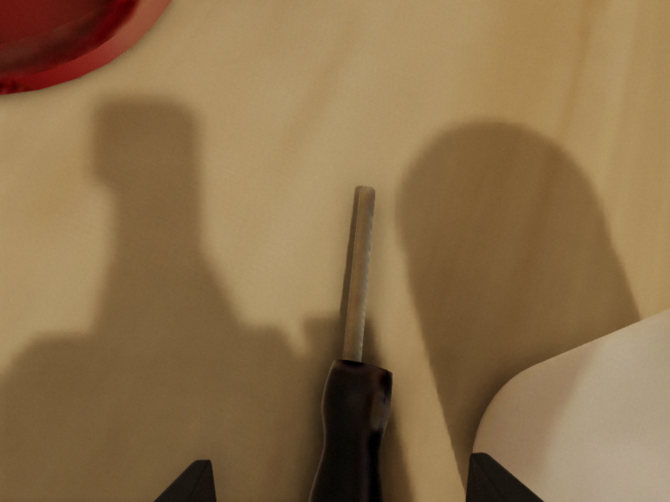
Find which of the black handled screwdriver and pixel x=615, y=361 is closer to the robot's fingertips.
black handled screwdriver
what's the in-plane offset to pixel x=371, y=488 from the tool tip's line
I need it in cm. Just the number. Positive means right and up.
0.8, -2.5
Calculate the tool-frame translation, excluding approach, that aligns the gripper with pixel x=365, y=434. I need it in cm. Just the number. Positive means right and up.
0.7, -1.6
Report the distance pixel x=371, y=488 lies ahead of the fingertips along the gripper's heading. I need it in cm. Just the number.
2.2
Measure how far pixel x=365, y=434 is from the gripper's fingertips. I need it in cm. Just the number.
3.6
